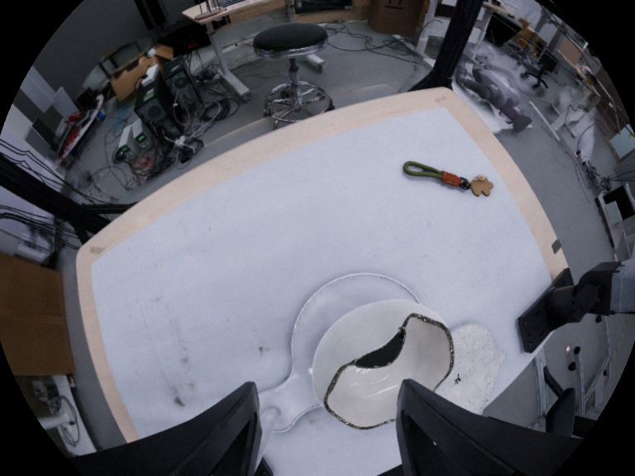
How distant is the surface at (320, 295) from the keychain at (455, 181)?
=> 268 millimeters
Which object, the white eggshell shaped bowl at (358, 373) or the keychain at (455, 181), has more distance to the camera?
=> the keychain
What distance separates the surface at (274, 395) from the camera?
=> 229 millimeters
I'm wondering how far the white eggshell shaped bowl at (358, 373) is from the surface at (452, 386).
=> 130 millimeters
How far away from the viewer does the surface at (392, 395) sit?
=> 210 millimeters
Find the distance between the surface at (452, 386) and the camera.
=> 214 millimeters
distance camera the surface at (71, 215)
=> 663 millimeters
